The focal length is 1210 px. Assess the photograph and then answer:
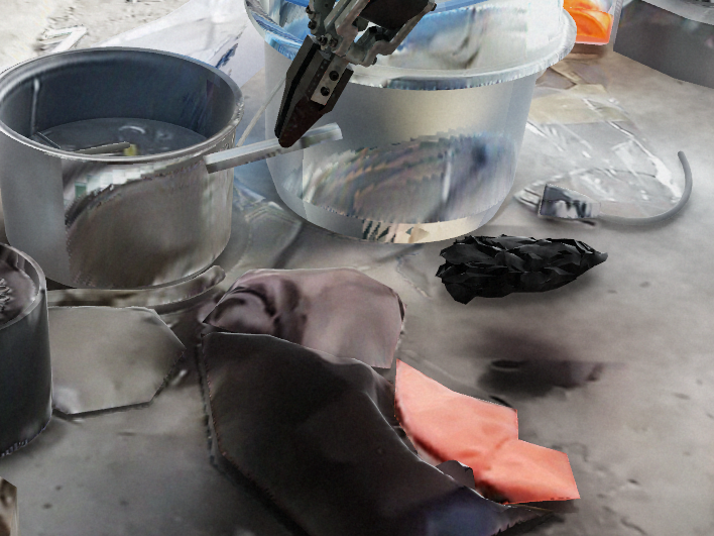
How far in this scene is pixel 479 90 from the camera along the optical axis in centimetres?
82.6

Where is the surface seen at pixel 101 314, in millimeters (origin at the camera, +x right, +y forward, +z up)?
(-160, 758, -29)

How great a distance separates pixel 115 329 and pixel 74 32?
20.05 inches

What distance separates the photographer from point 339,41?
2.115ft

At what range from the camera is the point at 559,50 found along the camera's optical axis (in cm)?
84.8

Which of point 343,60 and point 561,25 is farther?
point 561,25

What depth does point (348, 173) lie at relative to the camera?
0.86m

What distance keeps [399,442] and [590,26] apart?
677mm

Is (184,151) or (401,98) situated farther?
(401,98)

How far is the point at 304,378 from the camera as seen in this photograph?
2.274ft

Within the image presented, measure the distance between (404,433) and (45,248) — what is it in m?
0.27

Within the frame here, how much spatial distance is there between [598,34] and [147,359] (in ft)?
2.21

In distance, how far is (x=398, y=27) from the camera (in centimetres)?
64.5

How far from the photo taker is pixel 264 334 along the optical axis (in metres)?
0.75

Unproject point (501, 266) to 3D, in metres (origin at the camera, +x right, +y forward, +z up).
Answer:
(0.098, 0.821, 0.001)

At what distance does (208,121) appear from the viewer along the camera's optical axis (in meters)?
0.88

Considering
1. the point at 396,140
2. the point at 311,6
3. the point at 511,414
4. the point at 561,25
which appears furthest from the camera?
the point at 561,25
